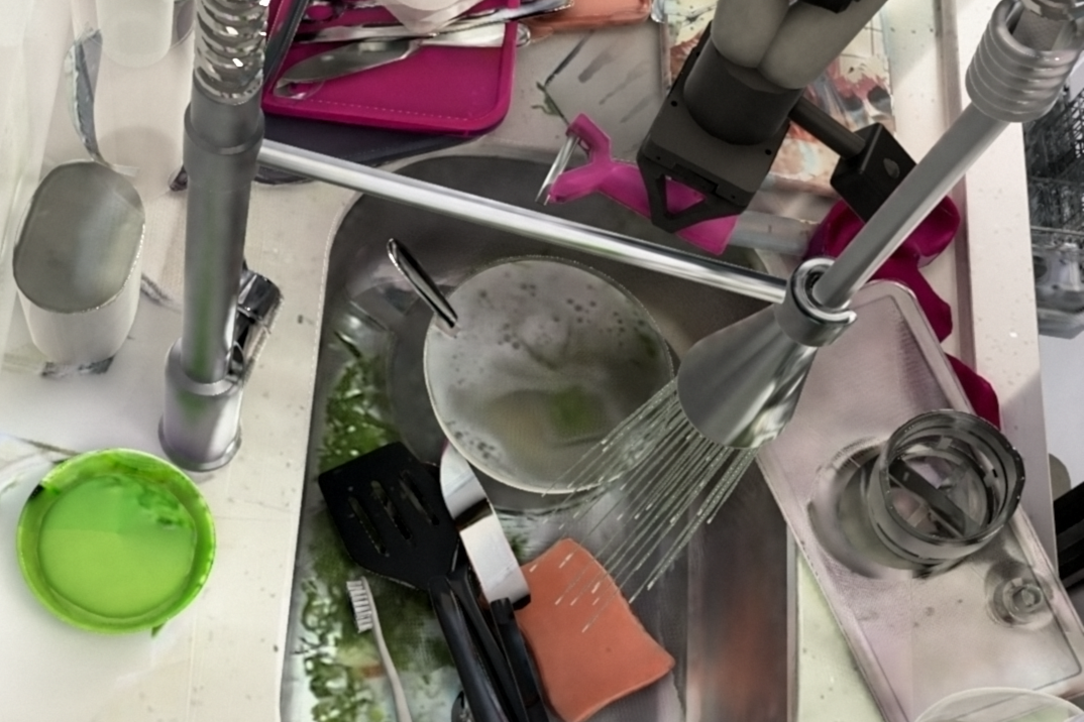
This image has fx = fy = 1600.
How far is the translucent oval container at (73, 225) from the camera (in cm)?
89.8
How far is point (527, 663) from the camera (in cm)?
104.9
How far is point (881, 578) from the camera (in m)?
0.934
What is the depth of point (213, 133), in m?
0.602
